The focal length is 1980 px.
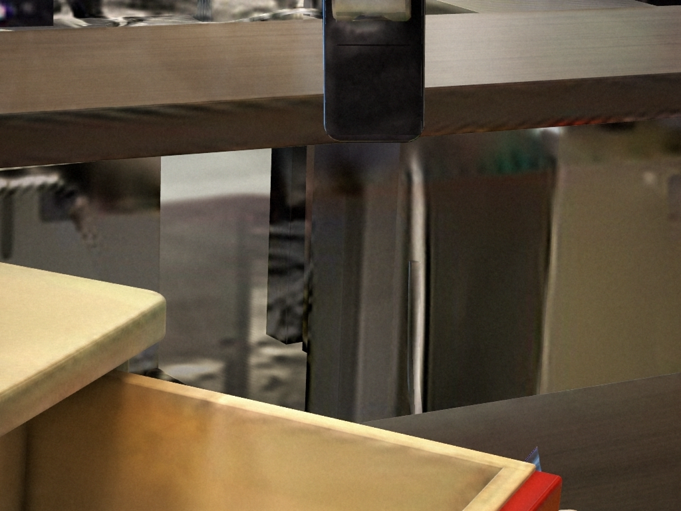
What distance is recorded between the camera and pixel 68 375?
1.329 feet

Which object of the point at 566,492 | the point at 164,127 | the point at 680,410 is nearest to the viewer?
the point at 164,127

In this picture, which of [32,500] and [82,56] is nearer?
[32,500]

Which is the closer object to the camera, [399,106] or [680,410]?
[399,106]

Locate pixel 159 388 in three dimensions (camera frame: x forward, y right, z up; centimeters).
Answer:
(42.9, -3.9, -2.9)

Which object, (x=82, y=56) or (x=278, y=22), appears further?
(x=278, y=22)

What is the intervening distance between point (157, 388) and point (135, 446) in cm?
1.5

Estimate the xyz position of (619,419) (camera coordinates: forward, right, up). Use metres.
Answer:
(0.709, 0.100, -0.059)

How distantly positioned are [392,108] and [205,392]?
0.073 m

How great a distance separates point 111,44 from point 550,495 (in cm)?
32.3

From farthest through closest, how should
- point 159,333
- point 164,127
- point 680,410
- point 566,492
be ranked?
point 680,410, point 566,492, point 164,127, point 159,333

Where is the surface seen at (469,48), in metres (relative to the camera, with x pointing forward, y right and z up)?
(0.695, 0.045, 0.072)

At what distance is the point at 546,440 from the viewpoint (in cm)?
68.5

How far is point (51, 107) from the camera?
55.4cm

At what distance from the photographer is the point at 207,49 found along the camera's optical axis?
669 mm

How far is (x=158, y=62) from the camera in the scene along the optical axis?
2.093 ft

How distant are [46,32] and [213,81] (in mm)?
110

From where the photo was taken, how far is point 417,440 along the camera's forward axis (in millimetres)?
412

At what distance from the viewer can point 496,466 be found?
40.3 cm

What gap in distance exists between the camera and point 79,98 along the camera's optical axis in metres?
0.570

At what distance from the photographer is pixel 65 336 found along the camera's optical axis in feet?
1.368

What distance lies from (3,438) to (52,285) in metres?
0.038

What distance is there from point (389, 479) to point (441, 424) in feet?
0.933
